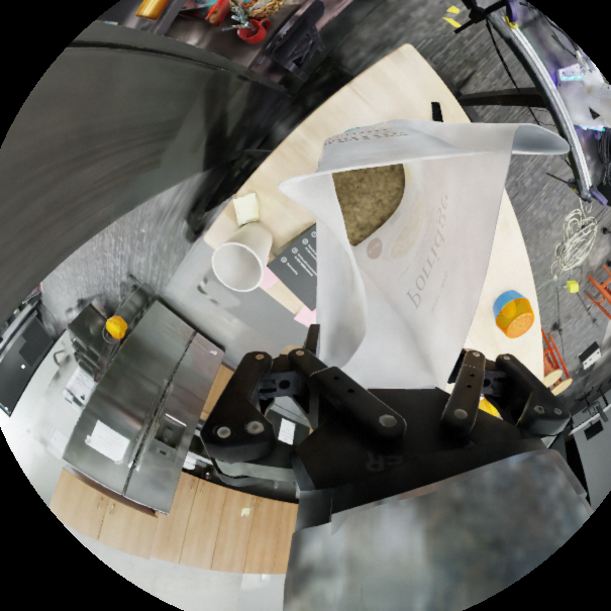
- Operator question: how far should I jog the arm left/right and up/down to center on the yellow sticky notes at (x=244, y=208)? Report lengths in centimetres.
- Jog 21.3 cm left and 11.0 cm up.
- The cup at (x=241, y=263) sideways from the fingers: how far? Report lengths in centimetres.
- About 22.6 cm left.
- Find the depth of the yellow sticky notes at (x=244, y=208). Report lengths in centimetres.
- Maybe 45.6 cm.
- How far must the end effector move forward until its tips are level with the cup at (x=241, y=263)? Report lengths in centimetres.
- 32.3 cm from the fingertips.
